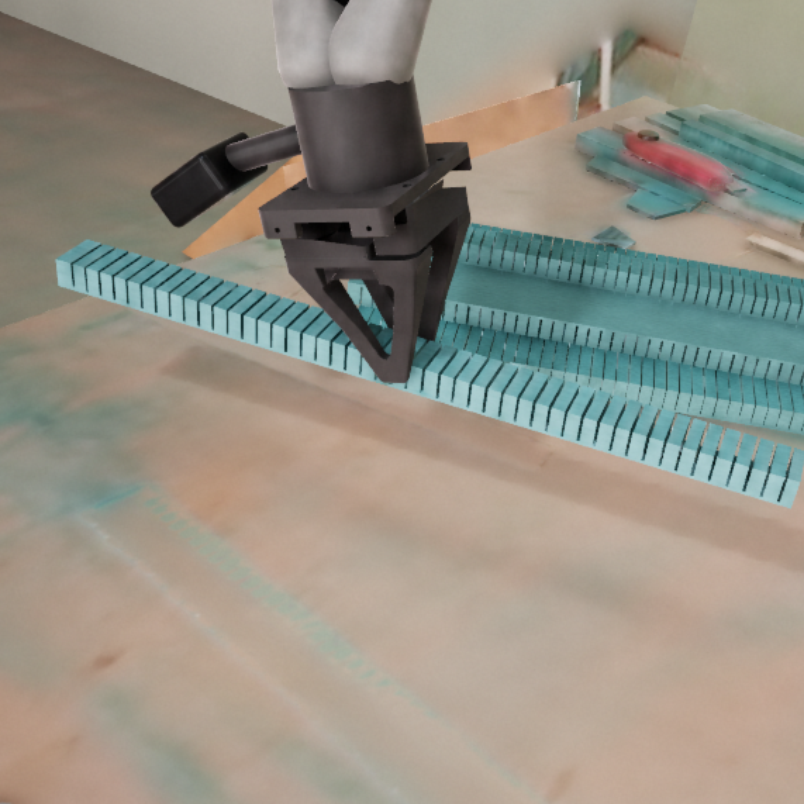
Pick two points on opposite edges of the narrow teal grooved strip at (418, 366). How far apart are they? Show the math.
True size ≈ 39.4 cm
Opposite edges: (56, 260), (801, 480)
Size in pixels = sqrt((801 - 56)^2 + (480 - 260)^2) = 777 px
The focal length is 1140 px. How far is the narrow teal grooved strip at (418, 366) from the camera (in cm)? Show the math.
Distance from the camera = focal length * true size / size in pixels = 1140 * 39.4 / 777 = 57.8 cm
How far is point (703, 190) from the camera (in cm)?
107.0
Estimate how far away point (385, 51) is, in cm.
49.0
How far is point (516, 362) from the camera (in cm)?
74.8
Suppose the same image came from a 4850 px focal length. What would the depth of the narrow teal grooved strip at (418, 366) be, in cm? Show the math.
Distance from the camera = focal length * true size / size in pixels = 4850 * 39.4 / 777 = 245.9 cm
